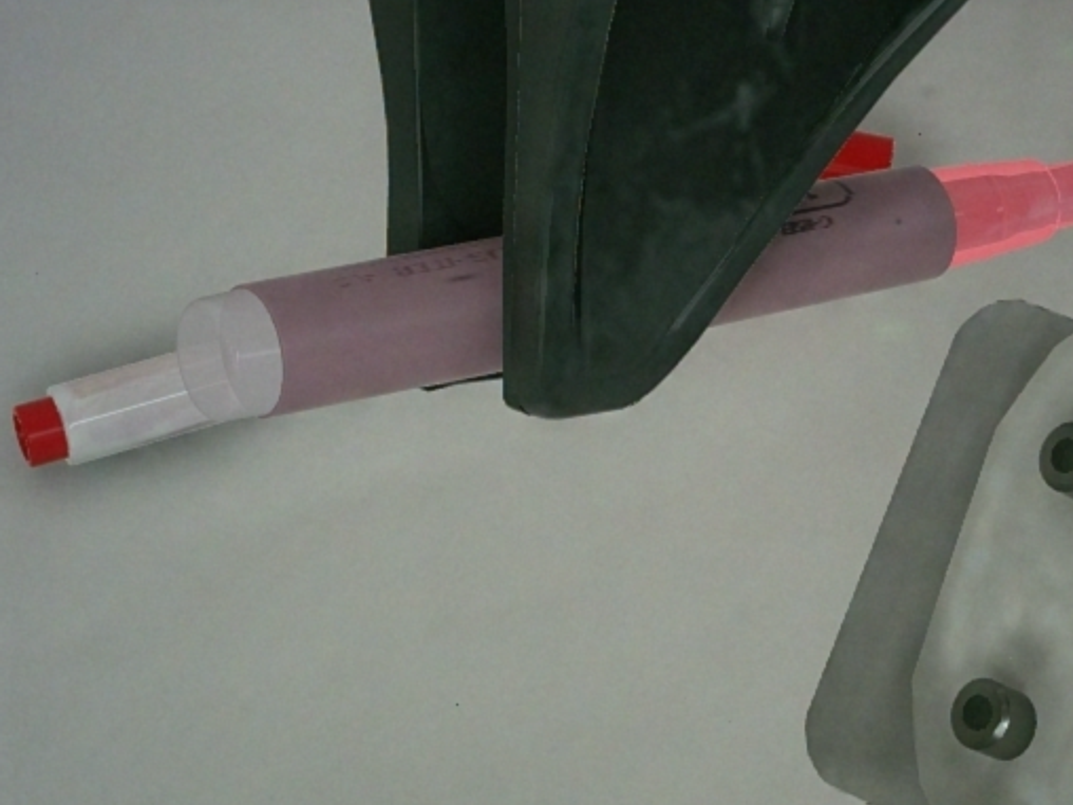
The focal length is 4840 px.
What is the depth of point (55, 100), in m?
0.592
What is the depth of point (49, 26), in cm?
59.8
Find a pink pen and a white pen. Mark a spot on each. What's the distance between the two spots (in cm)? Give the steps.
Pink pen: at (254, 328), depth ≈ 42.0 cm
White pen: at (146, 387), depth ≈ 55.8 cm
Offset in the image plane ≈ 2.9 cm
Depth offset = 55.8 − 42.0 = 13.8 cm
Total distance = √(offset in the image plane² + depth offset²) = √(2.9² + 13.8²) = 14.1 cm
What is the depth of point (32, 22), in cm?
59.9
